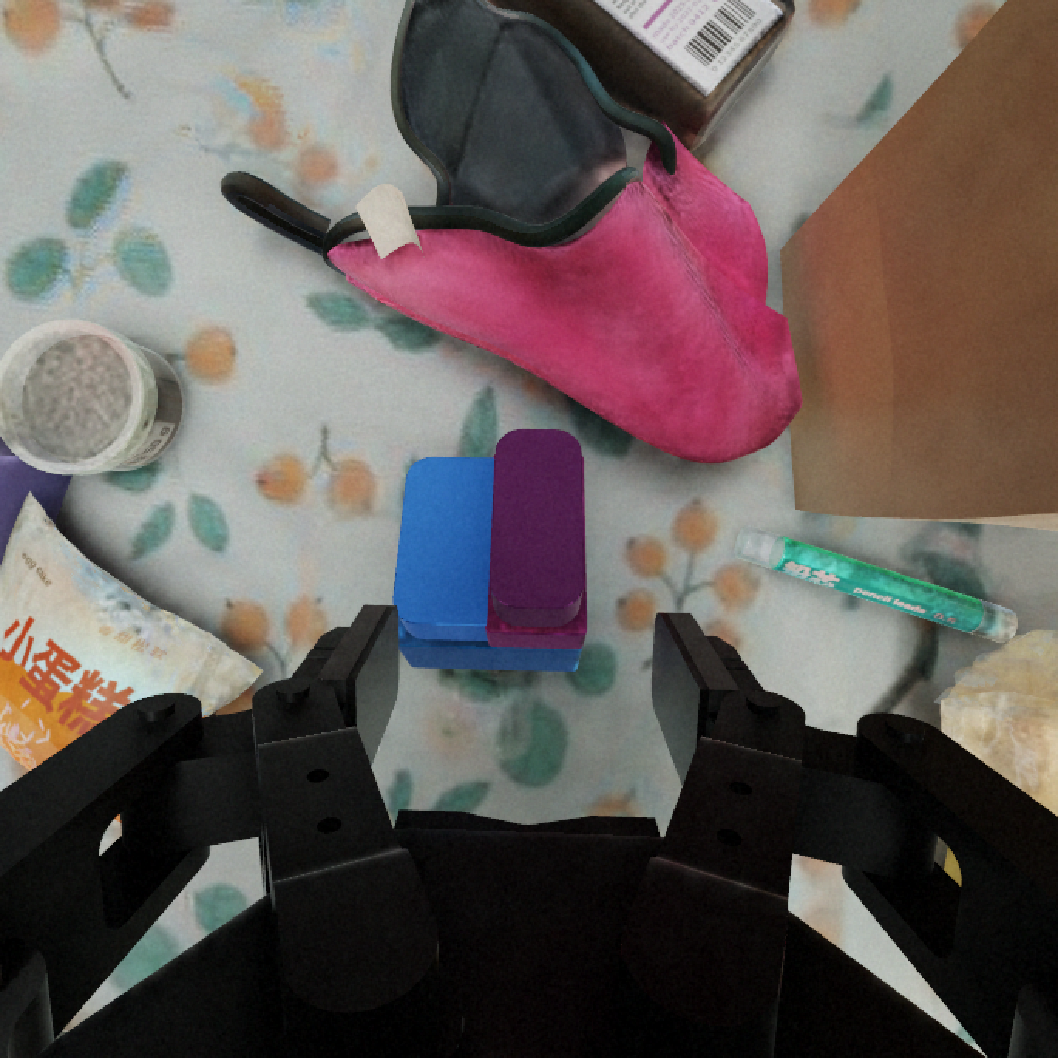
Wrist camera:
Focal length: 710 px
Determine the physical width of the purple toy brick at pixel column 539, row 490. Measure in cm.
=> About 2.8 centimetres
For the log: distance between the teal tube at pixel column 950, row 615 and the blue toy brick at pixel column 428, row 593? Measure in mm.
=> About 203 millimetres
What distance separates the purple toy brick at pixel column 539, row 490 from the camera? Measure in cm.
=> About 21.6 centimetres
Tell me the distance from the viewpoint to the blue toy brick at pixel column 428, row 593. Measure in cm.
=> About 22.2 centimetres
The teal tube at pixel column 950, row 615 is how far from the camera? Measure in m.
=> About 0.273 metres
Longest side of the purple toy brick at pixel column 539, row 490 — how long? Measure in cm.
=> About 6.9 centimetres
